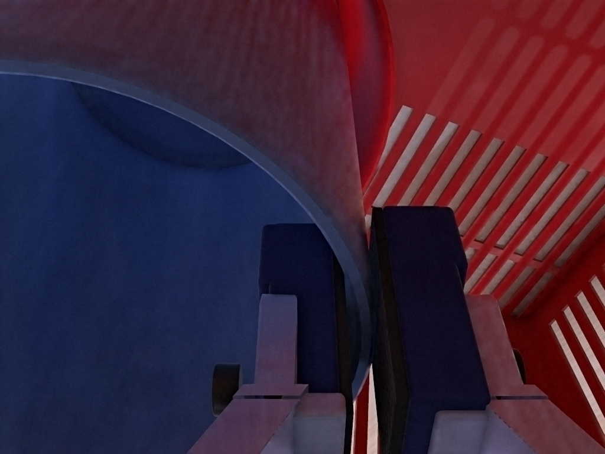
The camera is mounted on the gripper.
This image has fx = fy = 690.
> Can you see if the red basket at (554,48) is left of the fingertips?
No
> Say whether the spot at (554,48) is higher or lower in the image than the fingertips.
Higher
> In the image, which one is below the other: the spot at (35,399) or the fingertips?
The spot at (35,399)
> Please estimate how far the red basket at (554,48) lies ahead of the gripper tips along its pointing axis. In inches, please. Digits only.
3.8
